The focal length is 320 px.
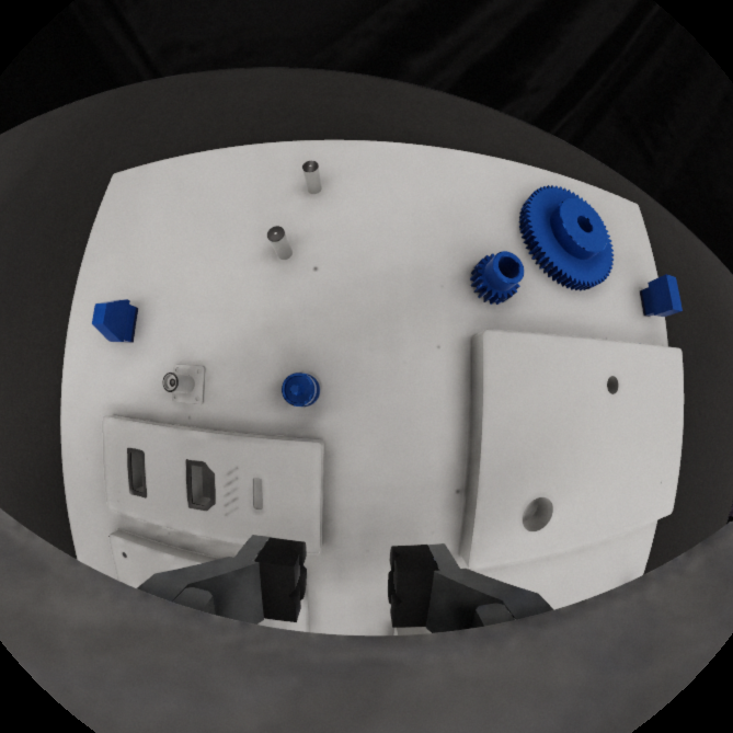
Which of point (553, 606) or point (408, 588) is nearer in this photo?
point (408, 588)

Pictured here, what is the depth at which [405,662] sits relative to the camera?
0.02 metres

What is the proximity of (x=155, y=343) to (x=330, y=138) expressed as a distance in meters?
0.15

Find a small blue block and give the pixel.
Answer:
(115, 323)

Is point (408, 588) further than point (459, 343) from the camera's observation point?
No

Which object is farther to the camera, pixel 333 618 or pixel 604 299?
pixel 604 299

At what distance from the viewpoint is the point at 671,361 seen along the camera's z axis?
128mm

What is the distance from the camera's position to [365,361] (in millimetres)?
136

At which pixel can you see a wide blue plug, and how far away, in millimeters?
[652, 301], 134 millimeters

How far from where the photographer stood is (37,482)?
12.8 centimetres

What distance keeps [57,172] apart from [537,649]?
0.40 m

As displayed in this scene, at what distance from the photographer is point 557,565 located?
0.13m

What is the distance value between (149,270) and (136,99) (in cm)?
21.8

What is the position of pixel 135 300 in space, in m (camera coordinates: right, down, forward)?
(-0.123, -0.034, 0.135)

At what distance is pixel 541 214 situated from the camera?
0.447ft

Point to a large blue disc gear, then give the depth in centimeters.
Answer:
[559, 226], 12.9 centimeters

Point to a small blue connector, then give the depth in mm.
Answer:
[296,388], 112 mm

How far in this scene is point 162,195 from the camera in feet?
0.47

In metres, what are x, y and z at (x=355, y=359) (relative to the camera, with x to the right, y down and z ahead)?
(-0.005, -0.003, 0.136)

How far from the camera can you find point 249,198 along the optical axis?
0.14 m

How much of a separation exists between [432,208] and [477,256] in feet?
0.11
